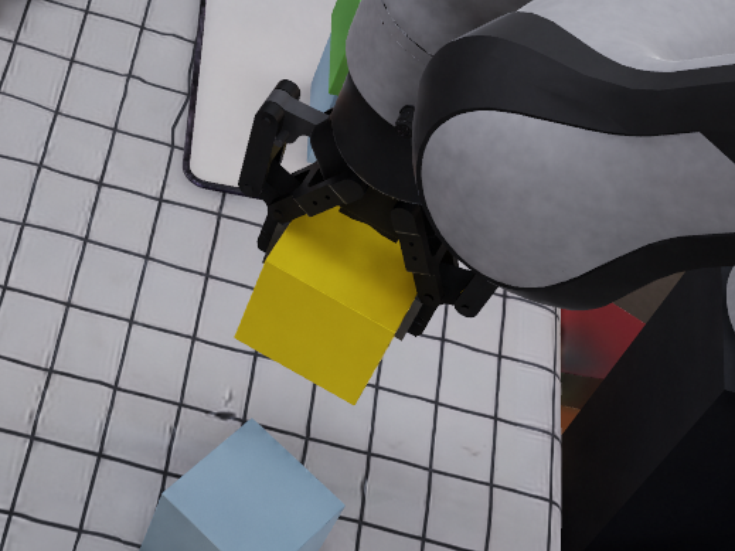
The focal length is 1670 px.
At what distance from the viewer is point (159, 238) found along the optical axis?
3.374 feet

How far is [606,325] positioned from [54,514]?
782mm

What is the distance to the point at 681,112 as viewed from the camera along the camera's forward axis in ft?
1.600

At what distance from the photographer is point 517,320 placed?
107.3 cm

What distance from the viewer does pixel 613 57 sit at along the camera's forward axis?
0.518 metres

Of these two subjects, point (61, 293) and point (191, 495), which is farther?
point (61, 293)

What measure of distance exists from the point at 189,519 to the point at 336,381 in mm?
105

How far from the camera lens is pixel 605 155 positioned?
0.506 m

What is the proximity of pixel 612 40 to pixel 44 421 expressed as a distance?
0.505 meters

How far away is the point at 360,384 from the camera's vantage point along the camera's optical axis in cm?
82.7

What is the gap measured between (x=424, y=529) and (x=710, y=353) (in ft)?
0.916

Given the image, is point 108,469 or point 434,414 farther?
point 434,414

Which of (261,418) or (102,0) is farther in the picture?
(102,0)

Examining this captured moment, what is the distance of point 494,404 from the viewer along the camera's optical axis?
3.385ft

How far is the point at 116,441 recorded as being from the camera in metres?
0.938

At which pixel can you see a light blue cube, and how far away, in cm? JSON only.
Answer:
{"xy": [214, 537], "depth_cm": 84.6}

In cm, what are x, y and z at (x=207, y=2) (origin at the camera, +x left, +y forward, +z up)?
(11.1, 115.6, 18.9)

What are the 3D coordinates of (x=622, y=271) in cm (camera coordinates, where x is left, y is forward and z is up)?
(-8.0, 52.9, 0.1)
